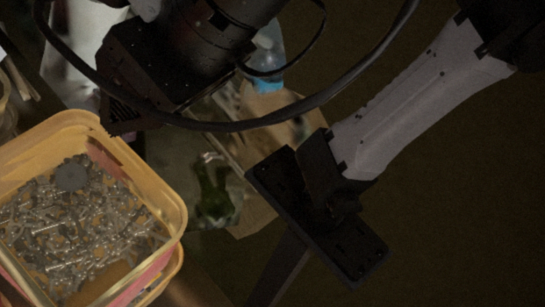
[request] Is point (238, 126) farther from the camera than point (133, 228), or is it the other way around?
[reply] point (133, 228)
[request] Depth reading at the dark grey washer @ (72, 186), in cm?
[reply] 54.6 cm
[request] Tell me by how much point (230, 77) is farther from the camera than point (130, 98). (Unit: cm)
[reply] 13.0 cm
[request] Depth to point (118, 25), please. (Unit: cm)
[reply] 34.1 cm
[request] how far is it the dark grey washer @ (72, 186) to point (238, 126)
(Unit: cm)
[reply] 33.7 cm
